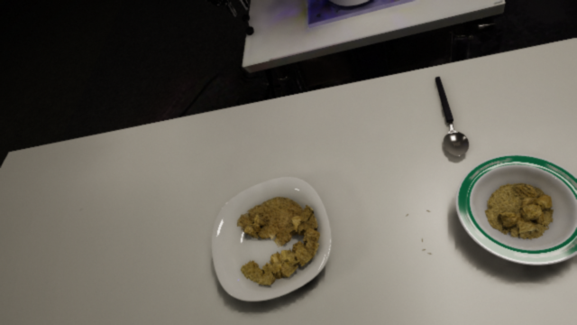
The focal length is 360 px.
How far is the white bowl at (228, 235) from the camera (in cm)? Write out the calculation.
Real size ≈ 21.2 cm
Opposite edges: (212, 259), (328, 220)
Size in pixels = sqrt((328 - 212)^2 + (259 - 220)^2) = 122 px
Distance from the camera = focal length * real size / size in pixels = 360 * 21.2 / 122 = 62.6 cm
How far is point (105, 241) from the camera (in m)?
0.775
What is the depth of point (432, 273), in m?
0.536
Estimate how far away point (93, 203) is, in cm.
84.8
